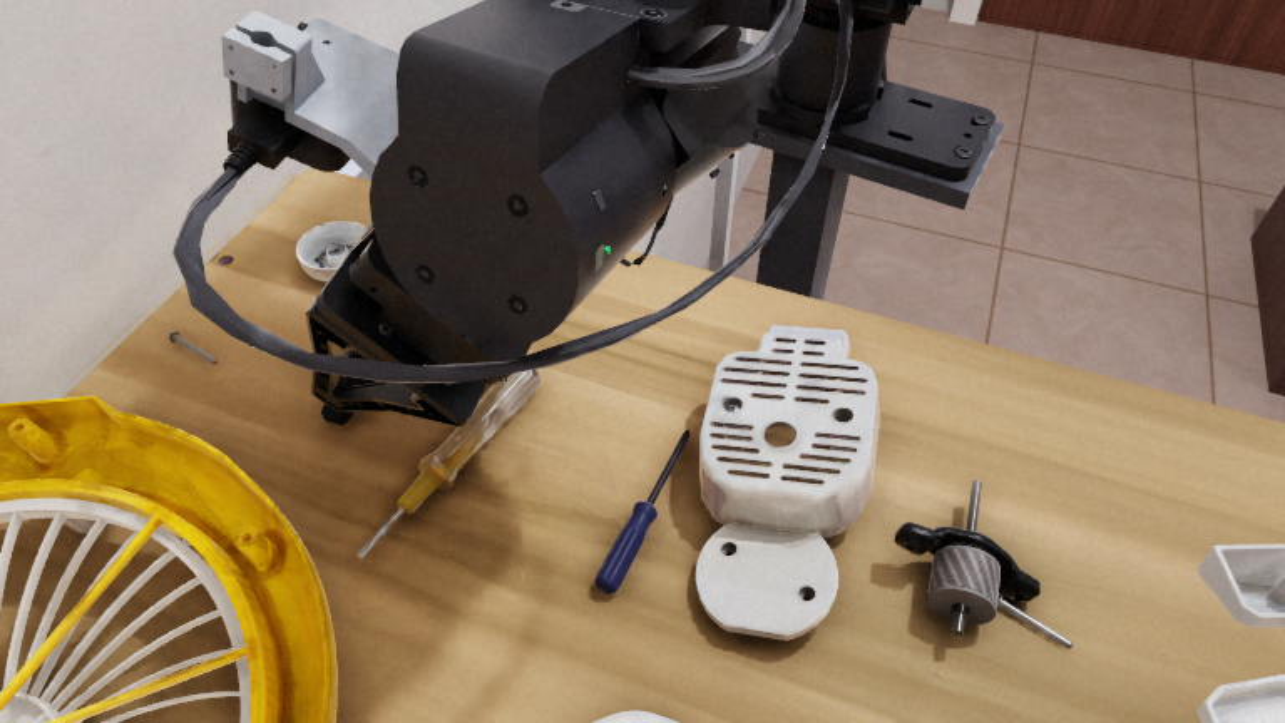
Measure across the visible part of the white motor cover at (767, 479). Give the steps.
True span ≈ 6.9 cm
Edges: (699, 472), (871, 491)
Span in pixels = √((871 - 699)² + (491 - 472)²) = 173 px
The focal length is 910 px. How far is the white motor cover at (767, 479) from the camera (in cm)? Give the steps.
Distance = focal length × true span / span in pixels = 910 × 6.9 / 173 = 36.3 cm
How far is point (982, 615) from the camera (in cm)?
33.6
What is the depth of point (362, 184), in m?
0.527
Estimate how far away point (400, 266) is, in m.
0.226
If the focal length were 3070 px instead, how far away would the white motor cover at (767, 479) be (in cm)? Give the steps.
Distance = focal length × true span / span in pixels = 3070 × 6.9 / 173 = 122.4 cm
